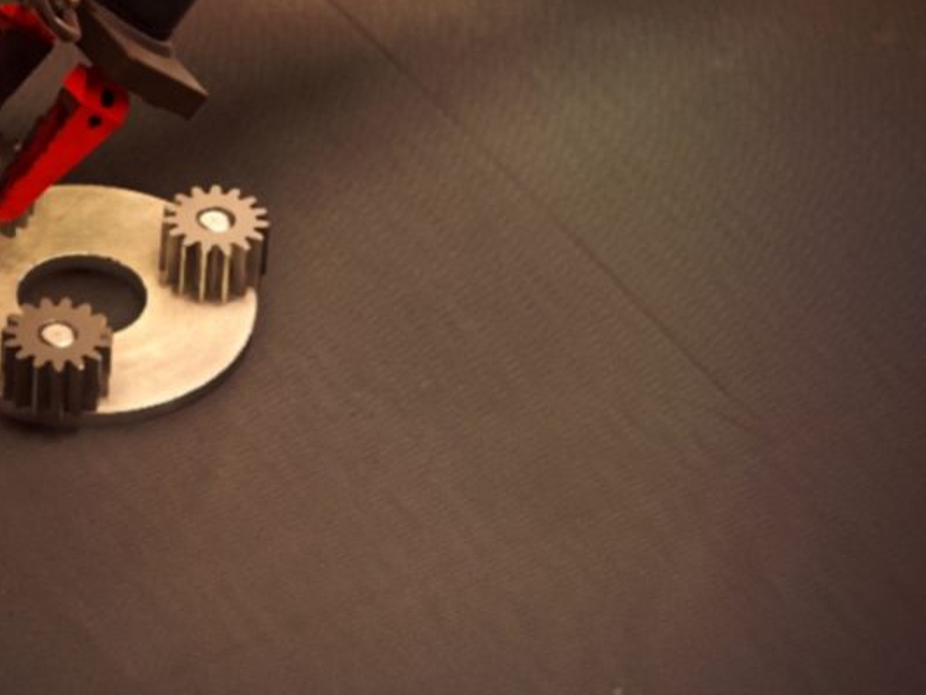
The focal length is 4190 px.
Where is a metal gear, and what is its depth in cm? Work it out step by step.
Location: (182, 254)
Endpoints: (214, 186), (214, 294)
Apparent size = 294 - 186 = 108 px
Real size ≈ 4.4 cm
Distance = focal length * real size / apparent size = 4190 * 4.4 / 108 = 170.7 cm
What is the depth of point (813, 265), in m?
1.706
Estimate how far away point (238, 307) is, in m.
1.646
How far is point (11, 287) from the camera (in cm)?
164.4
